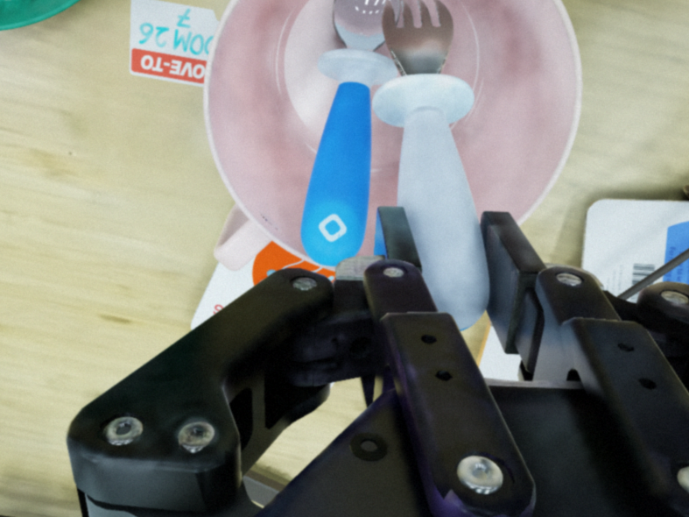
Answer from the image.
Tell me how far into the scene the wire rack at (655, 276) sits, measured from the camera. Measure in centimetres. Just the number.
27.5
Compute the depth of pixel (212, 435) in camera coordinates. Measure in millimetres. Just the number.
81
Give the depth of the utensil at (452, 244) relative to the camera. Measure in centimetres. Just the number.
15.8
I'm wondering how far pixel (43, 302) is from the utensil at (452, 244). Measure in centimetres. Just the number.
28.1
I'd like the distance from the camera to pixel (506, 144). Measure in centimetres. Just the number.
26.1
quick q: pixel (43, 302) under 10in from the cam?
no
